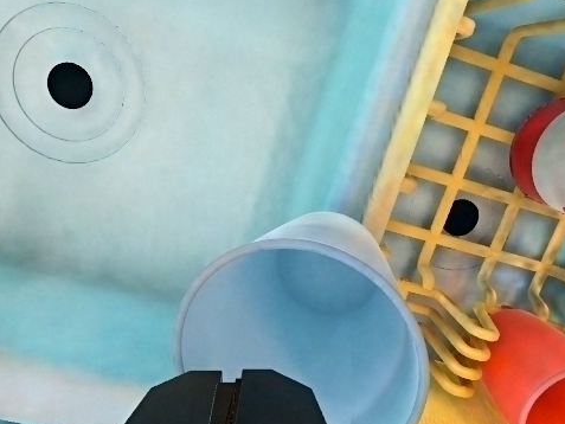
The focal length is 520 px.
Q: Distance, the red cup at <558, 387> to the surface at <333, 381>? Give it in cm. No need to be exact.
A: 13
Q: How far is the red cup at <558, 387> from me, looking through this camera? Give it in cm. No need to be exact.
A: 22
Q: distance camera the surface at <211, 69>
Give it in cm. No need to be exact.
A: 21
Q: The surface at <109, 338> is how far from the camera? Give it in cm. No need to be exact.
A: 20
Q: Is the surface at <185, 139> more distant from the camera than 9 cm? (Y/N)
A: Y
